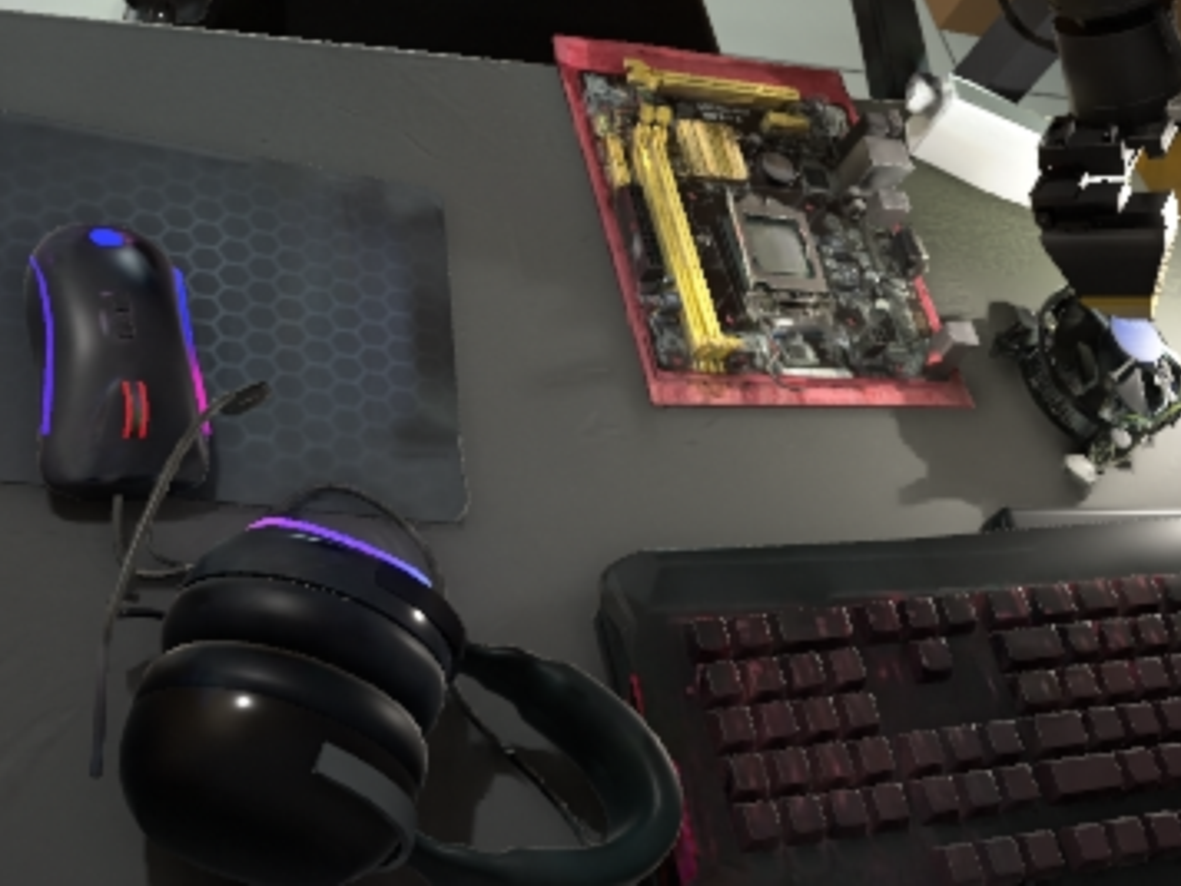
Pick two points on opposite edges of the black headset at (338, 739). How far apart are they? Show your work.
True size ≈ 11.3 cm
Edges: (219, 874), (454, 611)
Apparent size = √((454 - 219)² + (874 - 611)²) = 353 px
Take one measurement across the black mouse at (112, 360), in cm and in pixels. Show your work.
True size ≈ 5.8 cm
Edges: (36, 368), (195, 352)
Apparent size = √((195 - 36)² + (368 - 352)²) = 160 px
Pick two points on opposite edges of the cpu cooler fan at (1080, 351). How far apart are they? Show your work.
True size ≈ 8.9 cm
Edges: (1045, 301), (1143, 441)
Apparent size = √((1143 - 1045)² + (441 - 301)²) = 171 px
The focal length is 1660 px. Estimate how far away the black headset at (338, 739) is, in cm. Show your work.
Distance from the camera = focal length · true size / apparent size = 1660 · 11.3 / 353 = 53.1 cm
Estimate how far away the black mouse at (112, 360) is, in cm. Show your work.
Distance from the camera = focal length · true size / apparent size = 1660 · 5.8 / 160 = 60.2 cm
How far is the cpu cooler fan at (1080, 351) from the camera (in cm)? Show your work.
Distance from the camera = focal length · true size / apparent size = 1660 · 8.9 / 171 = 86.4 cm
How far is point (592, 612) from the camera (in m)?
0.70
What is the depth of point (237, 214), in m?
0.74
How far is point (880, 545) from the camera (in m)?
0.75
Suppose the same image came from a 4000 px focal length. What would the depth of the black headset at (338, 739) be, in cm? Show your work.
Distance from the camera = focal length · true size / apparent size = 4000 · 11.3 / 353 = 128.0 cm
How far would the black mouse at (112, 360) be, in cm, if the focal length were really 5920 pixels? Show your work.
Distance from the camera = focal length · true size / apparent size = 5920 · 5.8 / 160 = 214.6 cm
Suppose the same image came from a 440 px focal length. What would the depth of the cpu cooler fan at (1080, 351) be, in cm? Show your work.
Distance from the camera = focal length · true size / apparent size = 440 · 8.9 / 171 = 22.9 cm
